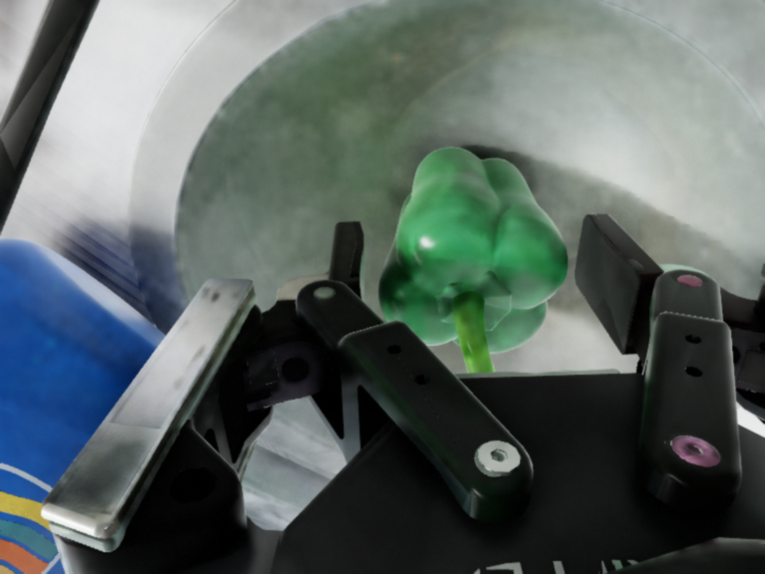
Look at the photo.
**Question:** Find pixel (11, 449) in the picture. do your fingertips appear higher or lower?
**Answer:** higher

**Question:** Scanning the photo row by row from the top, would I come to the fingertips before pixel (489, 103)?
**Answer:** no

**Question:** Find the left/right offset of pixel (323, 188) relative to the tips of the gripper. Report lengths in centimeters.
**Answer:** 4 to the left

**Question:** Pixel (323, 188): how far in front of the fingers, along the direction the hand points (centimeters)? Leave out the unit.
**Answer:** 2

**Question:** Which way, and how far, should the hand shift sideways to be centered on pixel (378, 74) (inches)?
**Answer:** 1 to the left

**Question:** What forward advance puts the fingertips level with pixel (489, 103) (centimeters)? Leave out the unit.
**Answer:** 2

